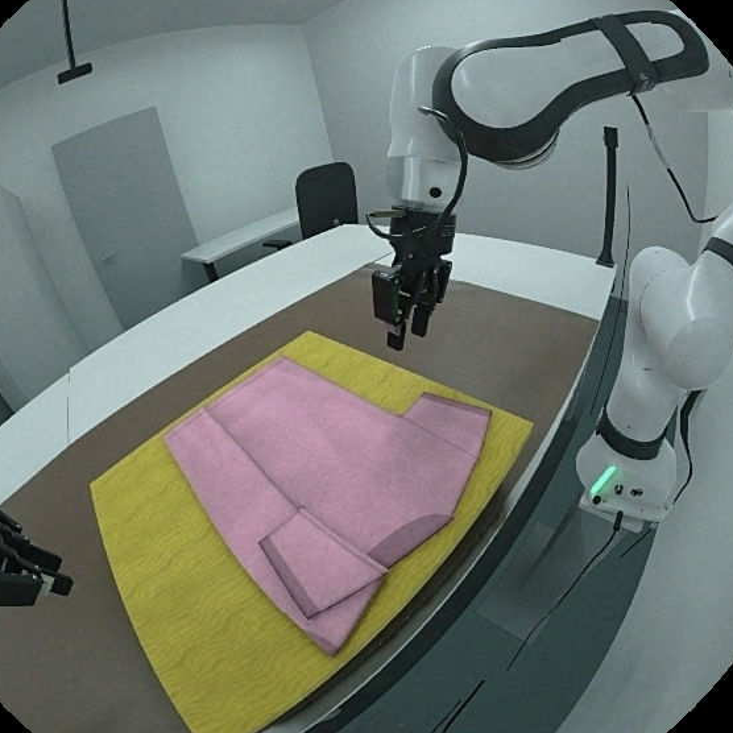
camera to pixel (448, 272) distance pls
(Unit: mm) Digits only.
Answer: 421
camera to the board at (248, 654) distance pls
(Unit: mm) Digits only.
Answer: 207
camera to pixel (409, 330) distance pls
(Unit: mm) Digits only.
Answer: 779
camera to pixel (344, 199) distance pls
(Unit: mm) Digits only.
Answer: 1944
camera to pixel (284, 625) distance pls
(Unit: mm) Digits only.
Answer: 232
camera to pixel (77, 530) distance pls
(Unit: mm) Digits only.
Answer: 421
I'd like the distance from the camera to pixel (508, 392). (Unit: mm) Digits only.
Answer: 565
